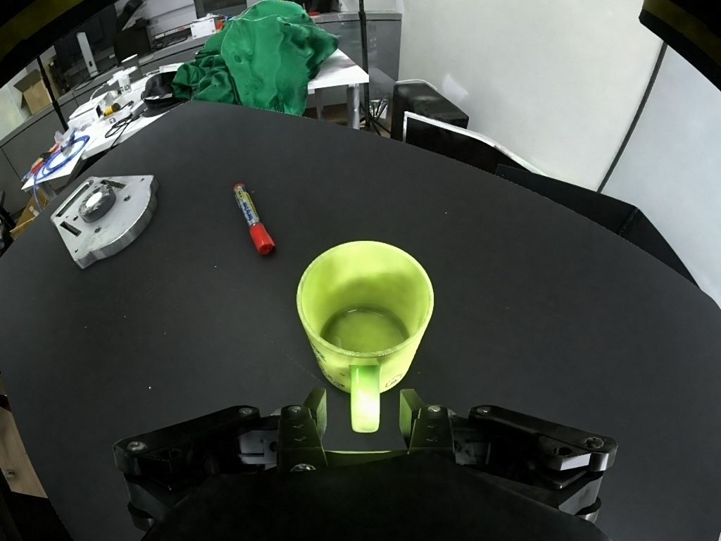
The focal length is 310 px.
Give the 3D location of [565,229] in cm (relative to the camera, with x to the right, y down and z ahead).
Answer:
(28.0, -5.5, 35.9)

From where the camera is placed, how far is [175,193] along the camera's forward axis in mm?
411

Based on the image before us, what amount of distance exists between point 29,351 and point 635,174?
4.320ft

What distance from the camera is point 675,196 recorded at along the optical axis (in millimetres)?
478

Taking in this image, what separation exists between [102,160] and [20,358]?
0.490m

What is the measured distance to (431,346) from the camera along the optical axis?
269 millimetres

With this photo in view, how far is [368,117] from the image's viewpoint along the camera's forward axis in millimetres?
1649

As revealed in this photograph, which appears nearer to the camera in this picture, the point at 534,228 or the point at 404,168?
the point at 534,228

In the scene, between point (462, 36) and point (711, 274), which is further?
point (462, 36)

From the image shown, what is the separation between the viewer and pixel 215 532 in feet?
0.056

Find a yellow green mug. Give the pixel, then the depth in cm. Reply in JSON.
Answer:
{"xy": [362, 292], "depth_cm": 26.5}

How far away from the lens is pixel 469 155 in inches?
36.40

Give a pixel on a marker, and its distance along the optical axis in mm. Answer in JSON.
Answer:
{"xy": [242, 194], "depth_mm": 371}

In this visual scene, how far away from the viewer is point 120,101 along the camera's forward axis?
87.7cm

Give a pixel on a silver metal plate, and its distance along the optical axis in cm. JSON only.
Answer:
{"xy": [124, 210], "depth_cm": 36.4}

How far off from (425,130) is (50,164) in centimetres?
132.3

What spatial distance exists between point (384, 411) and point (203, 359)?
17.3 cm

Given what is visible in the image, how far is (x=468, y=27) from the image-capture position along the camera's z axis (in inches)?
40.79

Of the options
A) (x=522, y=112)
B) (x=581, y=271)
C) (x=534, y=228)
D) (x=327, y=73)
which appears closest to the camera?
(x=581, y=271)

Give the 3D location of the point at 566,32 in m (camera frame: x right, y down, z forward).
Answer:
(0.643, -0.742, 0.613)
